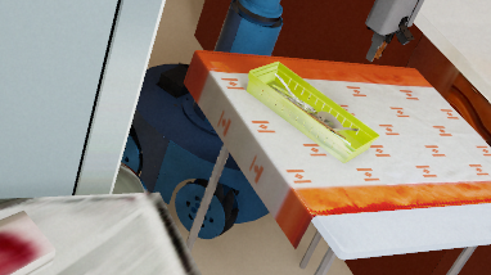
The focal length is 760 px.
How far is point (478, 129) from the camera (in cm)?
206.3
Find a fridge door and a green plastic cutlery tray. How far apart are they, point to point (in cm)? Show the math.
Fridge door: pixel (94, 174), depth ≈ 116.1 cm
Green plastic cutlery tray: pixel (262, 77), depth ≈ 169.4 cm
Gap across the image ≈ 33.6 cm
Depth gap = 169.4 - 116.1 = 53.3 cm
Distance = sqrt(gap across the image^2 + depth gap^2) = sqrt(33.6^2 + 53.3^2) = 63.0 cm
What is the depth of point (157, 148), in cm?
227.1
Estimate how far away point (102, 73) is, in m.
1.05
